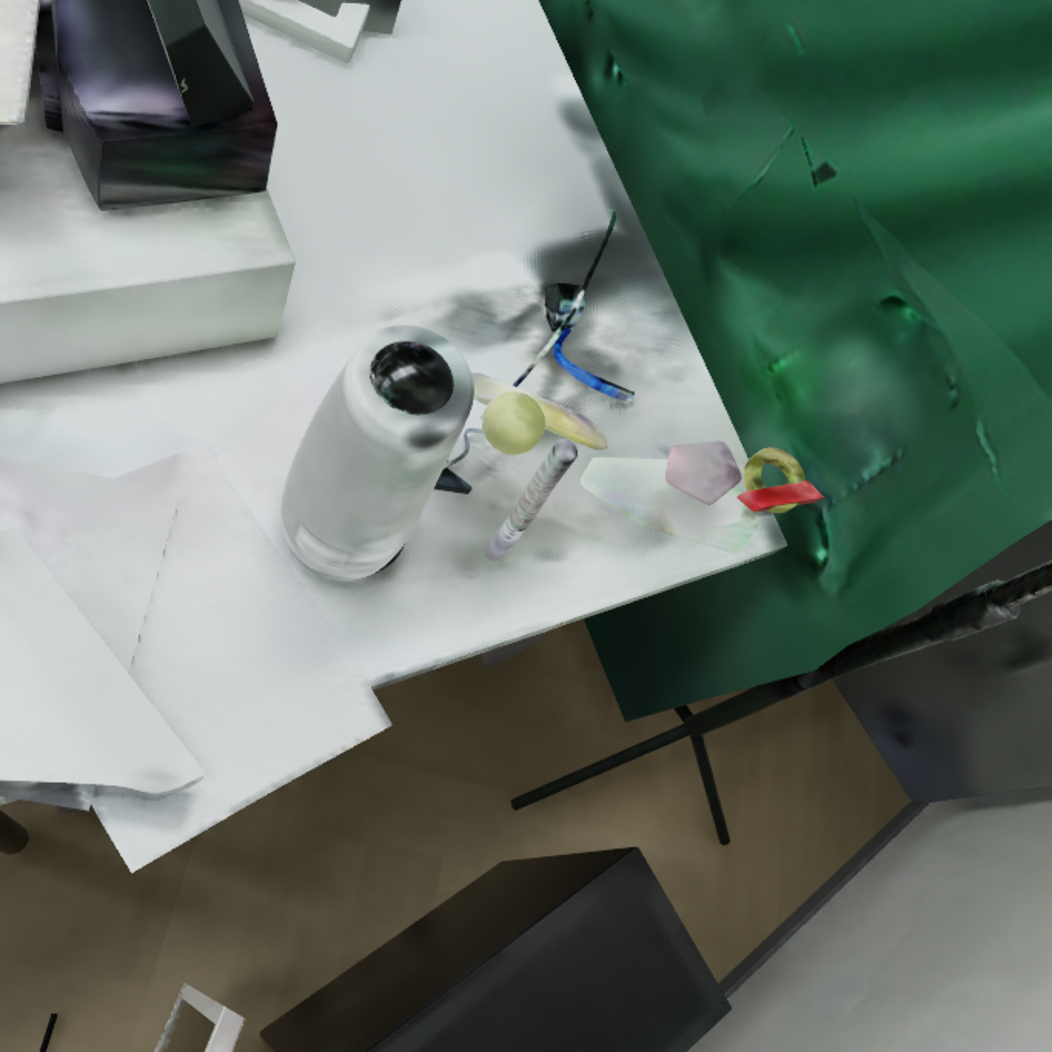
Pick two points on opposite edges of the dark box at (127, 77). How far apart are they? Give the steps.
Physical size ~ 15.2 cm
Edge pixels: (41, 88), (258, 63)
Size in pixels = sqrt((258 - 41)**2 + (88 - 63)**2) = 218 px
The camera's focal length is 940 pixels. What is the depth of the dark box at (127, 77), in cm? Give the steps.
Depth = focal length * physical size / size in pixels = 940 * 15.2 / 218 = 65.5 cm
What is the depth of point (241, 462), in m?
0.794
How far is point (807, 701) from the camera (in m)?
1.786
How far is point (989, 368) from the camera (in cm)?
81.8
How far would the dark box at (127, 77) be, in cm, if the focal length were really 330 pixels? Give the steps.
Depth = focal length * physical size / size in pixels = 330 * 15.2 / 218 = 23.0 cm
